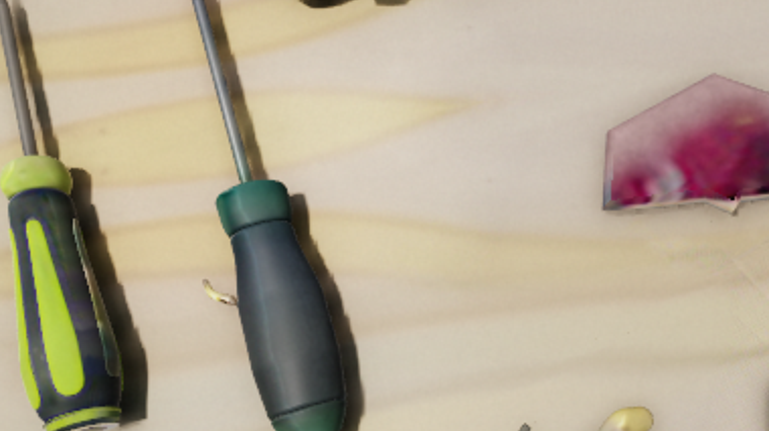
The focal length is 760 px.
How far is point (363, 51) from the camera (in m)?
0.357
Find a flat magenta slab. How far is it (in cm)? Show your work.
Location: (743, 136)
Edges: (705, 204), (710, 75)
Apparent span = sqrt((710 - 705)^2 + (204 - 75)^2) = 129 px
Physical span: about 5.8 cm
Depth = focal length * physical span / apparent span = 760 * 5.8 / 129 = 34.2 cm
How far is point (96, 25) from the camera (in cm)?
36.4
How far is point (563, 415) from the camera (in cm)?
32.6
